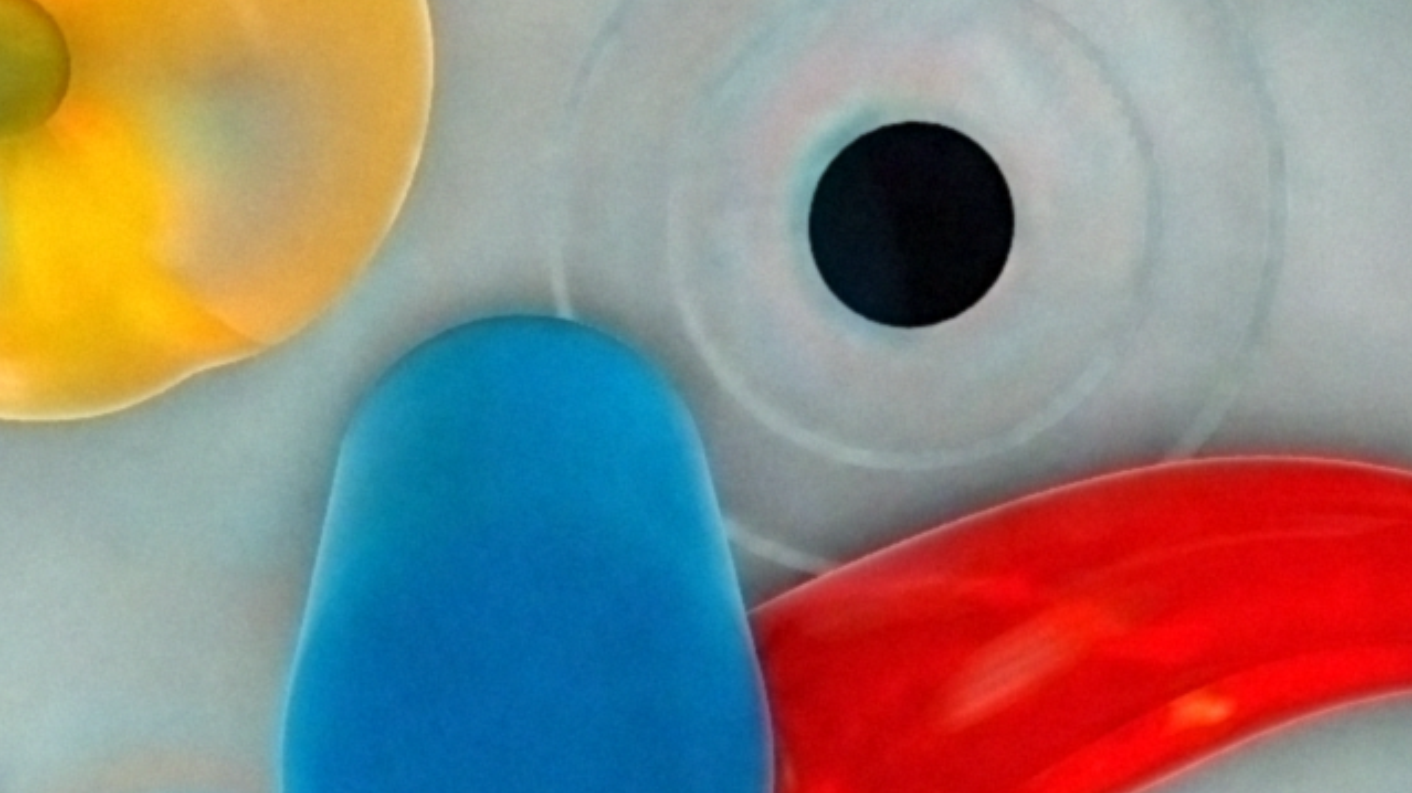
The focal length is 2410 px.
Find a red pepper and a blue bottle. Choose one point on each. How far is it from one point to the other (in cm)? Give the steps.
Red pepper: at (1013, 736), depth ~ 18.8 cm
Blue bottle: at (586, 573), depth ~ 14.7 cm
Difference in the image plane ~ 3.7 cm
Depth difference = 18.8 - 14.7 = 4.1 cm
Total distance = sqrt(difference in the image plane**2 + depth difference**2) = sqrt(3.7**2 + 4.1**2) = 5.5 cm
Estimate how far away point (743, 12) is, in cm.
19.8
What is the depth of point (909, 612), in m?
0.190
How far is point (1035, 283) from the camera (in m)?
0.207
